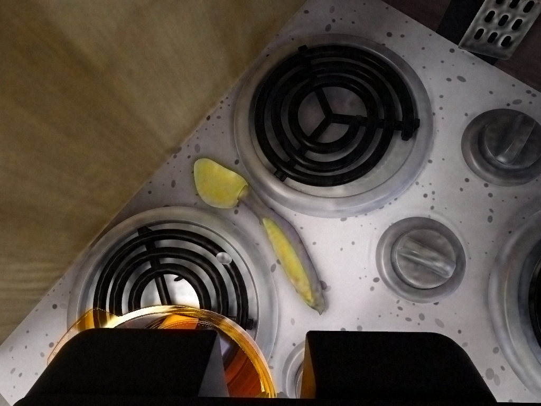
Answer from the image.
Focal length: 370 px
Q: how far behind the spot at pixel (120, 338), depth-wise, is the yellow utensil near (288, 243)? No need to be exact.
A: roughly 19 cm
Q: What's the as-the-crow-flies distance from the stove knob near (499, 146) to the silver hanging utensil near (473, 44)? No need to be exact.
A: roughly 6 cm
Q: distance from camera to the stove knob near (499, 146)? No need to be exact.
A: roughly 24 cm
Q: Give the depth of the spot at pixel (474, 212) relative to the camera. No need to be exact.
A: roughly 24 cm
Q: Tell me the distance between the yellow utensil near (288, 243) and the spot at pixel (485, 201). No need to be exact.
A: roughly 13 cm
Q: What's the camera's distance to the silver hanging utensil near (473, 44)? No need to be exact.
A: roughly 23 cm
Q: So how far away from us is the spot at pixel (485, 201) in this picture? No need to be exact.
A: roughly 24 cm
